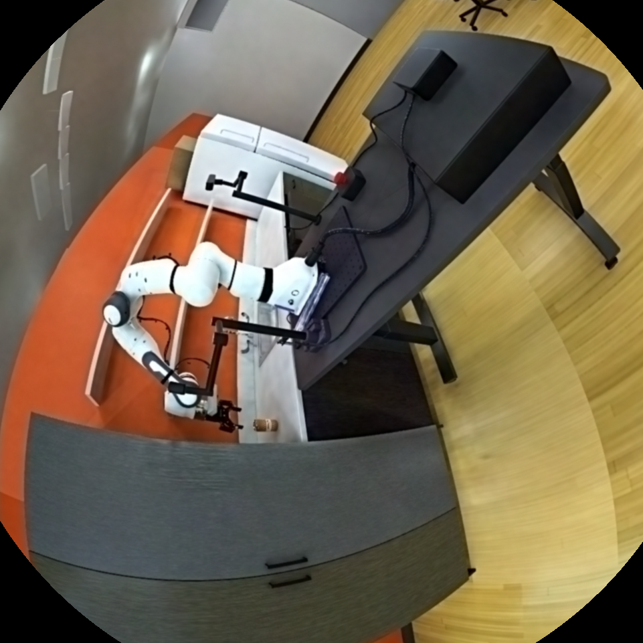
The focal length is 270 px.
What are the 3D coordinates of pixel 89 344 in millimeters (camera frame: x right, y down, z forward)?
(-1369, 143, 1158)

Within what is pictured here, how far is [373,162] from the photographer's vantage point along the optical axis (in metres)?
0.709

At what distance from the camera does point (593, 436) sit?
58.5 centimetres

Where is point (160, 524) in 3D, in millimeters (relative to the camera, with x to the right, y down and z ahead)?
(-465, 584, 513)

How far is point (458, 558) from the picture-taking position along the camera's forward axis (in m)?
0.807

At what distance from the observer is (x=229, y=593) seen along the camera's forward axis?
46.3 cm

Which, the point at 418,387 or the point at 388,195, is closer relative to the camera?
the point at 388,195

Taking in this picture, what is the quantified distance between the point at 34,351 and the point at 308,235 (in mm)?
1734

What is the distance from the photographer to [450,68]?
31.0cm

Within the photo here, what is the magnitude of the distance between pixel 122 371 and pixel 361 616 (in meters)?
1.636

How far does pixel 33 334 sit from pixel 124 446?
1247 millimetres

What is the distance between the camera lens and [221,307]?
5.860 ft

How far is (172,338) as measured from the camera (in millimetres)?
1482

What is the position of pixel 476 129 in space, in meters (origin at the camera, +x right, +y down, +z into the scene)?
(0.241, -0.300, 0.290)

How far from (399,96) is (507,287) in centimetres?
103.4

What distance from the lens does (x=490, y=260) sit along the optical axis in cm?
119.4

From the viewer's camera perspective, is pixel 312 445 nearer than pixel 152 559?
No

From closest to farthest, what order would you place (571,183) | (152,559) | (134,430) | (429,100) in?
(429,100), (152,559), (571,183), (134,430)

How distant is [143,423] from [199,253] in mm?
1010

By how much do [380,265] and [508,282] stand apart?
911 millimetres

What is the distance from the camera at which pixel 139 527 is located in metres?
0.473

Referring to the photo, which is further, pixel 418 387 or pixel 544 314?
pixel 418 387

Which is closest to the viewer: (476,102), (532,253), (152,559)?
(476,102)
